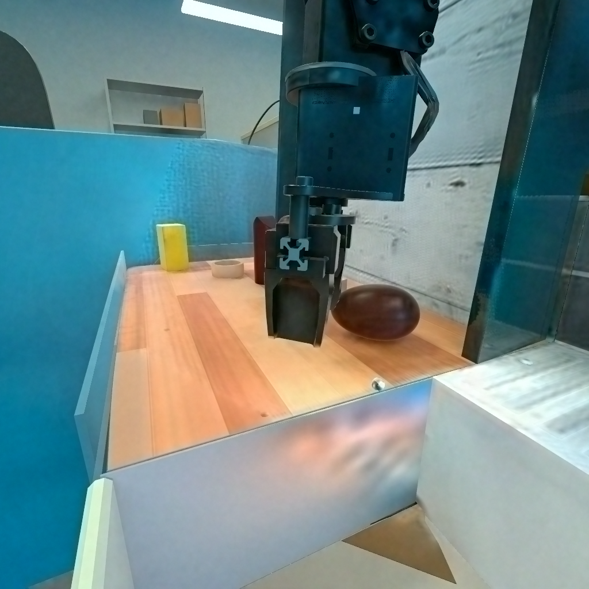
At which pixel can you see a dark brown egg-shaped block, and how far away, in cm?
[385,319], 21.1 cm

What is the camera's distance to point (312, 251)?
0.387 ft

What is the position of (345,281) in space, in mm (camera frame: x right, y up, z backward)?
(52, 13, -337)

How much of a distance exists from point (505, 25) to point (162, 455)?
1.006 ft

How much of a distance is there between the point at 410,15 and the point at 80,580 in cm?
20.9

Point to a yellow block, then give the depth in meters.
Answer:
(175, 259), 0.436 meters

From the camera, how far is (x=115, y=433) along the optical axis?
0.143 metres

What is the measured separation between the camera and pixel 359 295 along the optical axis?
22.2cm

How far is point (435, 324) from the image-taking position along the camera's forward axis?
0.862ft

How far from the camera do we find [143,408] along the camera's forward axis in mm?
159

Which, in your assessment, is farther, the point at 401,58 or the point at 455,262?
the point at 455,262

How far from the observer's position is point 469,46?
231mm

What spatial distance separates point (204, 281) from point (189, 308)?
96 mm

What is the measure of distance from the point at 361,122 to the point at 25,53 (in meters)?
1.416

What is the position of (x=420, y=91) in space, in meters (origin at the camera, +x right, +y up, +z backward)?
(0.049, 0.078, -0.127)

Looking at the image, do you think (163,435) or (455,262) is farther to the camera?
(455,262)

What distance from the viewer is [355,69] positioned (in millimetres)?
124

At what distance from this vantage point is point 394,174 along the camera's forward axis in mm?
131

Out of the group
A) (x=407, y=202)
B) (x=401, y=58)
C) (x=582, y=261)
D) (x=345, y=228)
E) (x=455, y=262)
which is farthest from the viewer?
(x=407, y=202)

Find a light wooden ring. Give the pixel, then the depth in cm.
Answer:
[234, 267], 40.2 cm
